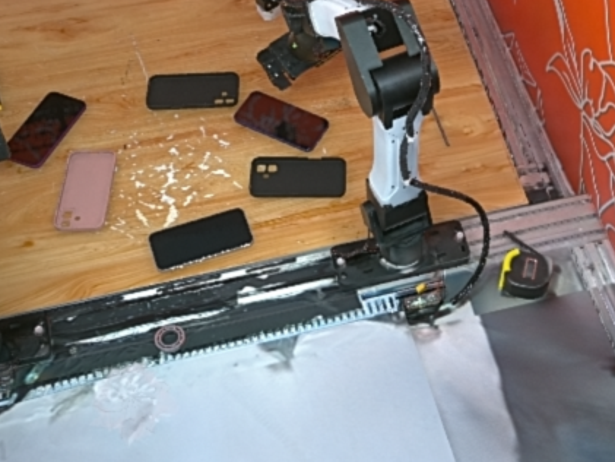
> Is the black rounded slab located at (x=319, y=171) out past 11ft from the camera?
Nope
> I want to know how far the pink phone case located at (x=82, y=199) is from the camera. No need to be exact. Use a full sentence.
The pink phone case located at (x=82, y=199) has a depth from the camera of 5ft.
> Does the black phone located at (x=269, y=122) sit beyond the 8ft mark from the camera?
Nope
> Determine whether point (x=53, y=31) is positioned at a distance of less than 10ft from the camera.
Yep
> the depth at point (x=249, y=453)? No need to be exact. Tell me briefly.
The distance from the camera to point (x=249, y=453) is 5ft.
> Depth of point (x=463, y=110) from the viewer? No need to be exact. Tell me briefly.
Measured from the camera, point (x=463, y=110) is 5ft away.
> Looking at this photo, what's the depth of point (x=235, y=331)? No need to be exact. Tell me briefly.
The distance between the lens and point (x=235, y=331) is 5ft.
> Estimate the distance from the camera to point (x=215, y=104). No need to be exact. Tell me briefly.
From the viewpoint of this photo, point (x=215, y=104) is 6ft away.
